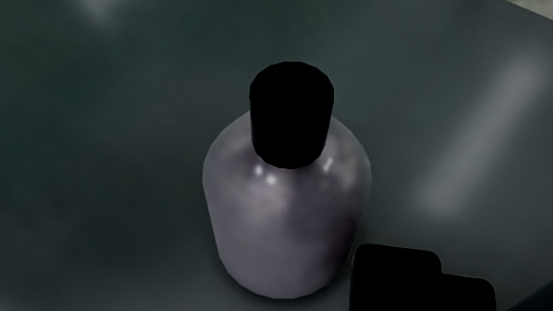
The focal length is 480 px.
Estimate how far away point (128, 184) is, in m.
0.344
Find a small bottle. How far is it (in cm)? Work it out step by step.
Location: (286, 231)
Edges: (206, 202), (364, 209)
Span in the image = √((364 − 206)² + (209 − 202)²) = 158 px
Physical span ≈ 7.6 cm
Distance = focal length × physical span / span in the image = 480 × 7.6 / 158 = 23.1 cm
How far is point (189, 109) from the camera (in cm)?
37.5
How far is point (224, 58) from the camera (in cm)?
39.9
